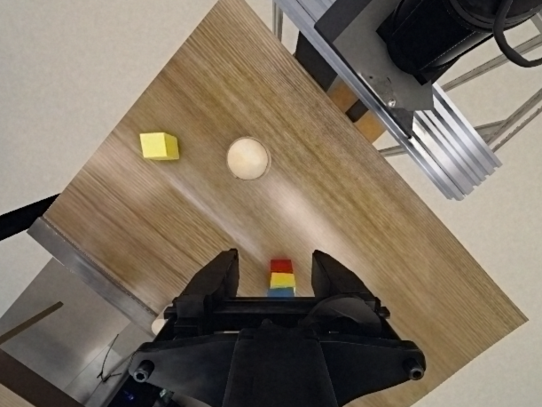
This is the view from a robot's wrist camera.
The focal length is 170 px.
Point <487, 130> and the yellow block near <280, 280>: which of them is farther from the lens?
point <487, 130>
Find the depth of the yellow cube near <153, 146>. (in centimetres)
21.3 centimetres
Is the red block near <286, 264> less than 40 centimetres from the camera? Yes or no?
yes
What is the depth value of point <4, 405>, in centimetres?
14.7 centimetres
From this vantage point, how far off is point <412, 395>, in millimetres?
300 millimetres
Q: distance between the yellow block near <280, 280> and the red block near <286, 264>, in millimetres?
35 millimetres
